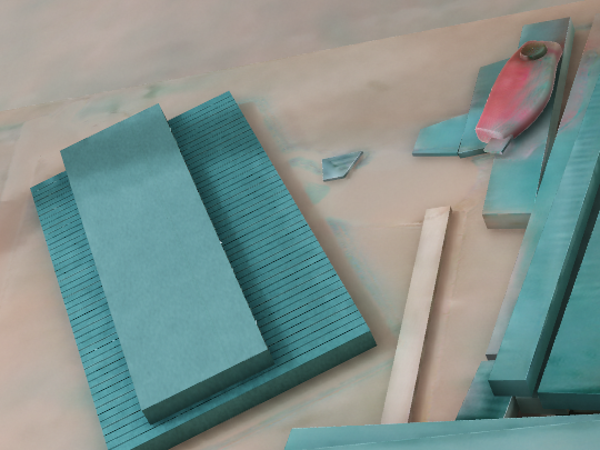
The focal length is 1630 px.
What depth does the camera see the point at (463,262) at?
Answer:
1.23 m
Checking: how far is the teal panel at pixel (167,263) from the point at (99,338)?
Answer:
0.08 m
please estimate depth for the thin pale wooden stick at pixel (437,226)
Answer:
1.27 m
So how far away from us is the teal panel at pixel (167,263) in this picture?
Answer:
1.31 m
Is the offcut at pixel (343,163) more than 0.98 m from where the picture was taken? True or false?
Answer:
true
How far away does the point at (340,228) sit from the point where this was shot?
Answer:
1.32 m
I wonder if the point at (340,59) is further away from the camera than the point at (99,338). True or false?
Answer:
true
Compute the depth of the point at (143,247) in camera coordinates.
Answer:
1.34 m
